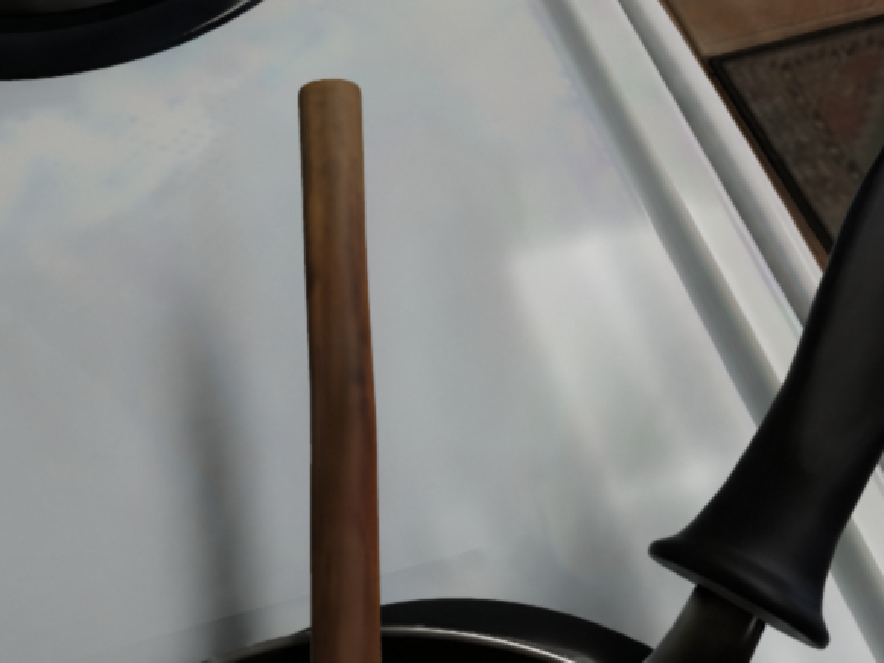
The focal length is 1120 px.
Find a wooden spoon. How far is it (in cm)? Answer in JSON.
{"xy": [338, 437], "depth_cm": 22.8}
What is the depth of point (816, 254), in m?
1.377
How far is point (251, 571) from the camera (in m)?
0.284
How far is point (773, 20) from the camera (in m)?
1.571
